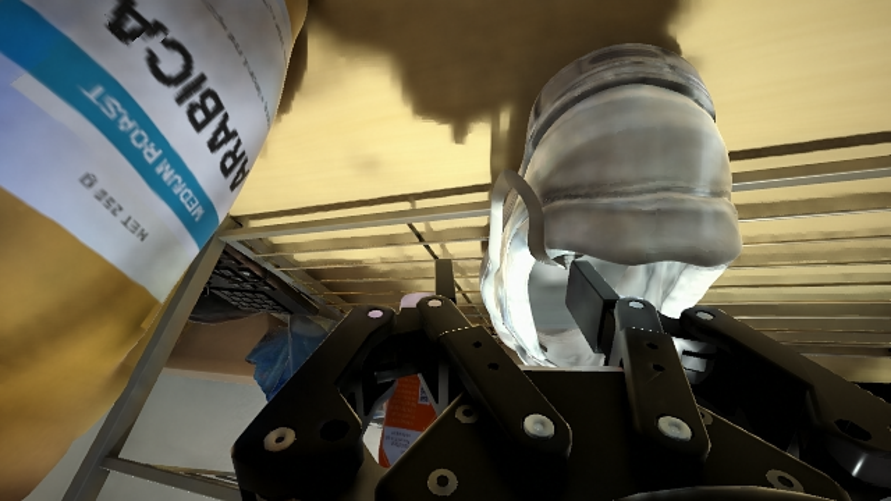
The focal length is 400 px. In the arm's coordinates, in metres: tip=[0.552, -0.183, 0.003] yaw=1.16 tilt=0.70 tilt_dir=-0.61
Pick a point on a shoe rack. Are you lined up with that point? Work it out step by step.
Shoe rack: pixel (103, 446)
Spot straight below the gripper: (509, 265)
Error right in the picture ≈ -0.261 m
Error up in the picture ≈ -0.173 m
Picture right, in the arm's axes = (cos(yaw), sin(yaw)) = (cos(1.16), sin(1.16)) = (0.399, 0.917)
Picture up, in the arm's axes = (-sin(yaw), cos(yaw)) = (-0.917, 0.399)
Move = error right · picture right + error up · picture up = -0.261 · (0.399, 0.917) + (-0.173) · (-0.917, 0.399) = (0.055, -0.308) m
Target = tip + move = (0.552, -0.183) + (0.055, -0.308) = (0.607, -0.491) m
Distance to move = √(0.055² + (-0.308)²) = 0.313 m
Lined up (within 0.02 m)? 0.313 ≥ 0.02, so no
